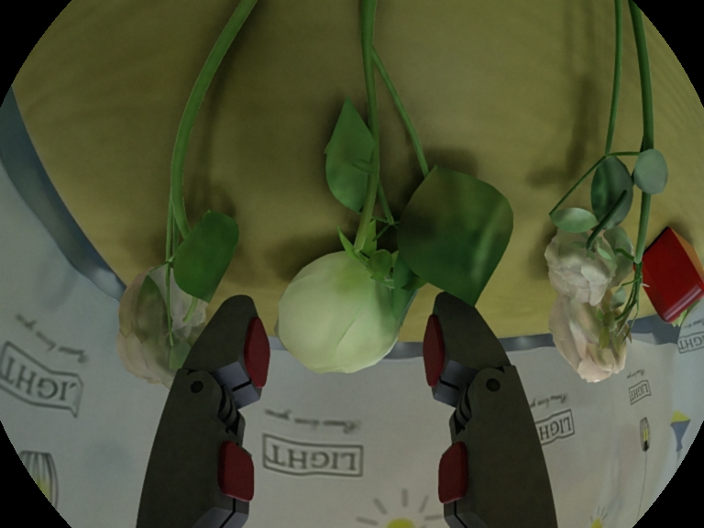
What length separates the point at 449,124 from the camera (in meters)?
0.084

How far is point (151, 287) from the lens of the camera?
0.337 feet

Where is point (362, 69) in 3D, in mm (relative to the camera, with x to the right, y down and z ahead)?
(3, -63, 70)

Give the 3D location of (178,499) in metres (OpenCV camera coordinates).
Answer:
(-0.054, 0.073, 0.046)

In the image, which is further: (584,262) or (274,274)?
(274,274)

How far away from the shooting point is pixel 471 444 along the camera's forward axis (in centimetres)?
6.5

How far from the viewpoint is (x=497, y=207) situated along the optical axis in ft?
0.282

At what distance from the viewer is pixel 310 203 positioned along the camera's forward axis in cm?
11.5

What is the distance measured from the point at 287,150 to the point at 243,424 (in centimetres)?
12.3

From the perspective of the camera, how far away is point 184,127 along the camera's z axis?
0.205ft

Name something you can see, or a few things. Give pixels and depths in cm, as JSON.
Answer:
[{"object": "pink peony spray", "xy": [594, 342], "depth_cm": 10.1}, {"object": "cream rose", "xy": [363, 295], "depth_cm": 11.5}]

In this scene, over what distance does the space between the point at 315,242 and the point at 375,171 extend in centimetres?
5.6

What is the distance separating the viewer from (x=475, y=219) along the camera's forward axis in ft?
0.296

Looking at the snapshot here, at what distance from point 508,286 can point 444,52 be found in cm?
16.4

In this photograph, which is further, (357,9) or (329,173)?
(329,173)

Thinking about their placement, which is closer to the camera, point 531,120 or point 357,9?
point 357,9

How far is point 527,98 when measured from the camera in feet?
0.233

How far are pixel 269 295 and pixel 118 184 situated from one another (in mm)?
122
